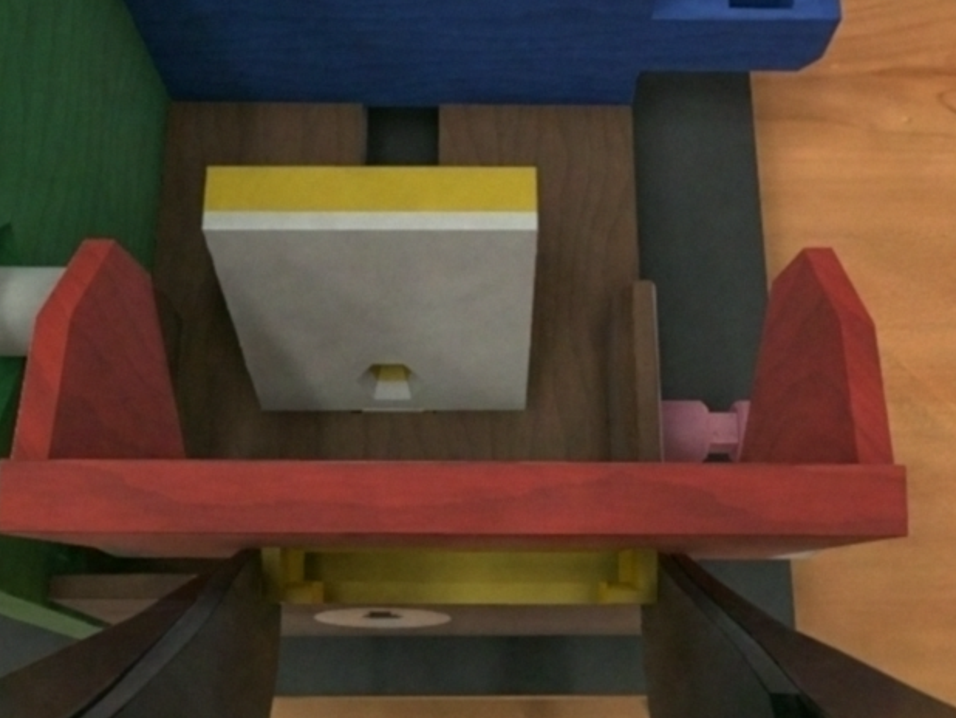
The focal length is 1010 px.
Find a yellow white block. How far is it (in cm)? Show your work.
Location: (351, 285)
Edges: (221, 288), (533, 290)
Apparent size = √((533 - 221)² + (290 - 288)²) = 312 px
Physical size ≈ 5.2 cm
Distance from the camera = focal length × physical size / apparent size = 1010 × 5.2 / 312 = 16.8 cm
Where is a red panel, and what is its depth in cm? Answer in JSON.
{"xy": [361, 531], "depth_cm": 11.0}
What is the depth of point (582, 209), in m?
0.212
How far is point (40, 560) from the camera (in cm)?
15.5
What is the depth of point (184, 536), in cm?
11.4
